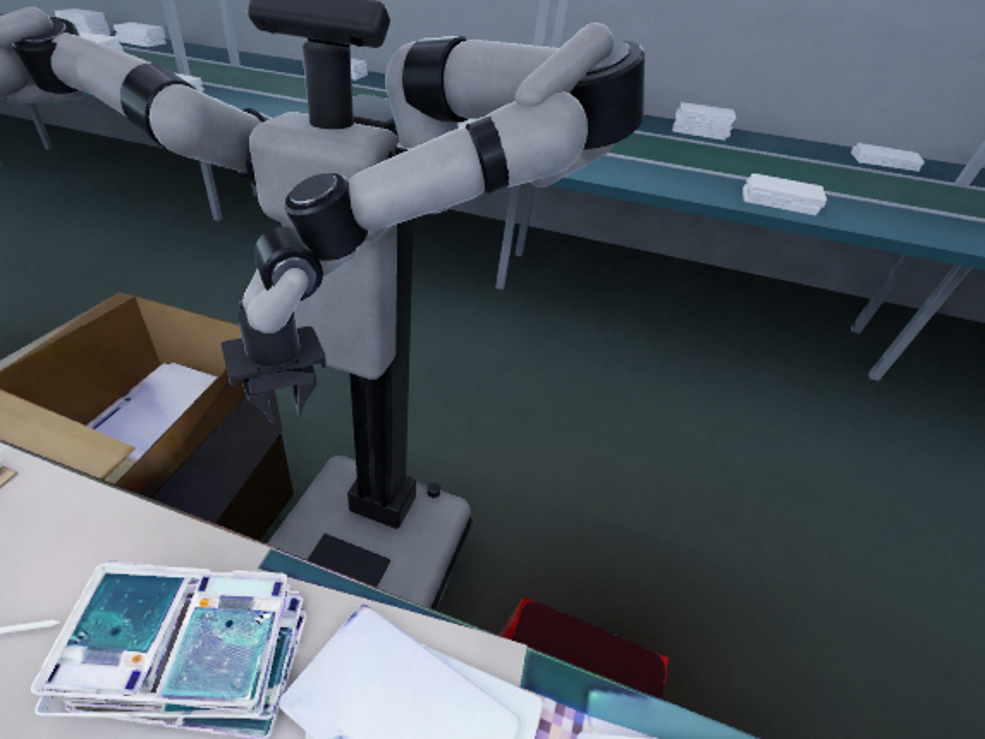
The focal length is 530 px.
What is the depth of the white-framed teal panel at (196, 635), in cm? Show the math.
Real span ≈ 24.9 cm
Opposite edges: (63, 628), (273, 640)
Apparent span = √((273 - 63)² + (640 - 628)²) = 210 px
Depth = focal length · real span / apparent span = 530 · 24.9 / 210 = 62.8 cm
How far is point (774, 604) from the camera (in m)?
1.588
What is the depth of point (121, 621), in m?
0.649
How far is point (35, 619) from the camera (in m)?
0.701
